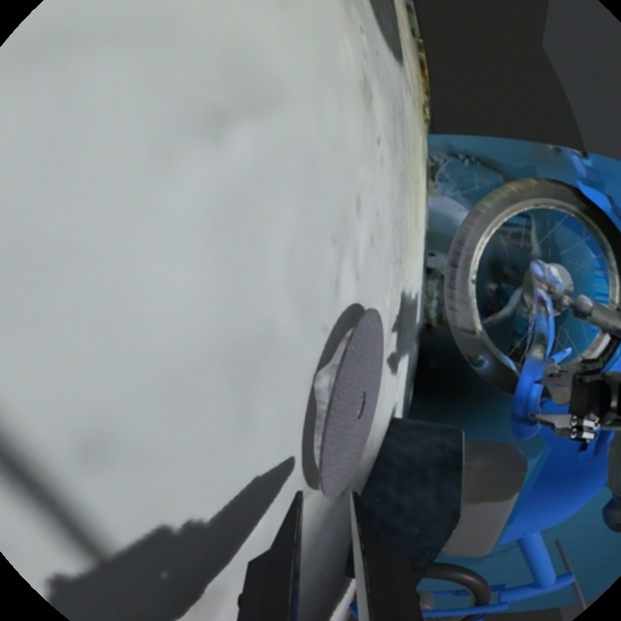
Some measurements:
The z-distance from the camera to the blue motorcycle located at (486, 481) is 52 centimeters.
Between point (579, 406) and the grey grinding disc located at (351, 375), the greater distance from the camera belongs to point (579, 406).
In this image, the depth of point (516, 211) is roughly 52 centimeters.
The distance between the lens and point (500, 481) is 51 centimeters.
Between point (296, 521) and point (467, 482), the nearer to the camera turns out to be point (296, 521).
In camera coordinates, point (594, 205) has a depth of 40 centimeters.
